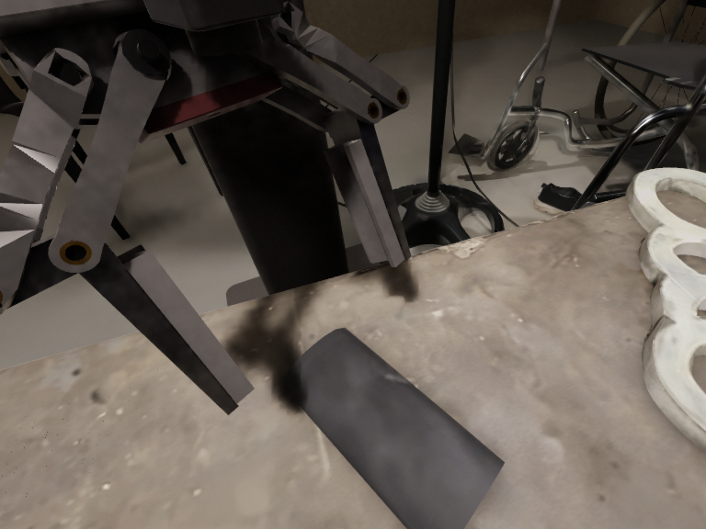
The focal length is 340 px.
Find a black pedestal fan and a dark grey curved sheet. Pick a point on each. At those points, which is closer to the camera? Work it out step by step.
Black pedestal fan: pixel (419, 216), depth ≈ 101.7 cm
Dark grey curved sheet: pixel (358, 402), depth ≈ 17.7 cm
Comparison: 17.7 < 101.7
Closer to the camera: dark grey curved sheet
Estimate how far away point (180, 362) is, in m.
0.107
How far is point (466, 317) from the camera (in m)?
0.229
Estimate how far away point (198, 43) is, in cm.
7.8
